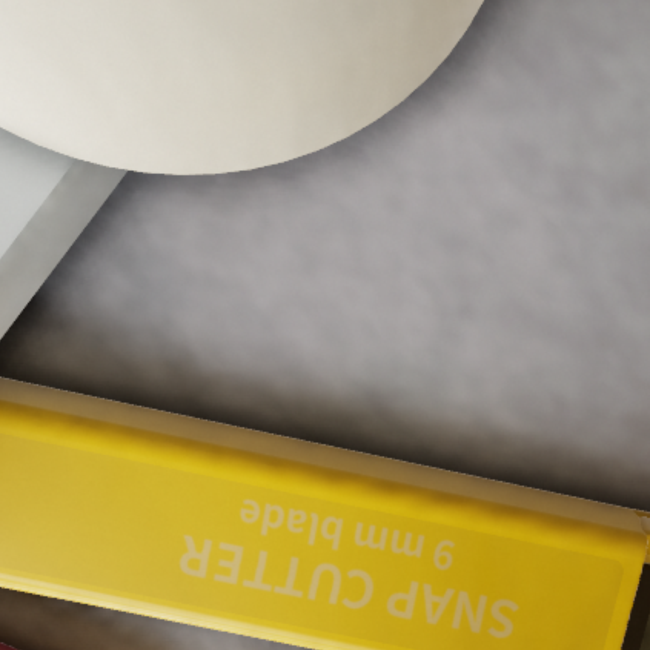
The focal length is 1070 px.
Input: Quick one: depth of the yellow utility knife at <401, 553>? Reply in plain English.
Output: It's 8.3 cm away.
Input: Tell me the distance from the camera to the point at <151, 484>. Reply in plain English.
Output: That's 8.5 cm.
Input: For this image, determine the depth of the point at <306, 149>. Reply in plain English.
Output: Close to 7.7 cm.
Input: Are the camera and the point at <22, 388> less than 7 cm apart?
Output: Nope
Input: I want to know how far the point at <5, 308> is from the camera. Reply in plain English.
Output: About 8.4 cm from the camera.
